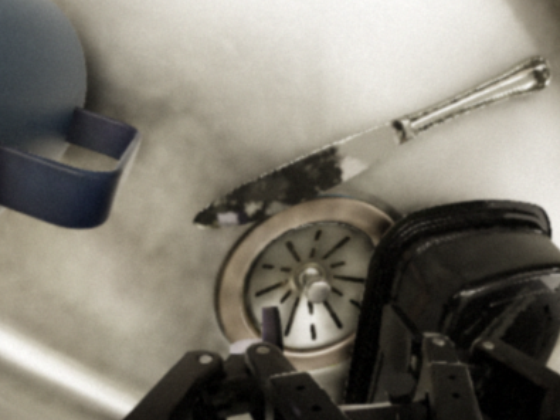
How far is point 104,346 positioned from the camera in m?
0.180

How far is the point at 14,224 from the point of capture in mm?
149

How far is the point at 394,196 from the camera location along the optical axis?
0.615 ft

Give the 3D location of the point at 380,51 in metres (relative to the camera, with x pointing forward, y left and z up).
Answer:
(0.159, -0.047, 0.074)

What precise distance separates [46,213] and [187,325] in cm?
13.6

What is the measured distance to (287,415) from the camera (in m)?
0.080

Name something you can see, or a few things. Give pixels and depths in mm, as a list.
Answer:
- knife [332, 173]: 172 mm

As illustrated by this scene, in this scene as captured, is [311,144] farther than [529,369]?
Yes

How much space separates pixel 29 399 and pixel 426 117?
0.830 feet

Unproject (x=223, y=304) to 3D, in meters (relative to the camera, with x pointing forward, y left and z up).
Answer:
(0.193, 0.030, -0.050)

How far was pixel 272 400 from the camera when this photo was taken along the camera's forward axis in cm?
8.8

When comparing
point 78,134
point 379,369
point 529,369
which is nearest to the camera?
point 529,369

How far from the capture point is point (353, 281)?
0.727ft

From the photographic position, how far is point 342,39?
15.4 cm

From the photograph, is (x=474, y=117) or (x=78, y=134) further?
(x=474, y=117)

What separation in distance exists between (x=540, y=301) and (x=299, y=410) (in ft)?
0.538

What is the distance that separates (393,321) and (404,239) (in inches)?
2.23

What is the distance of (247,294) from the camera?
198mm
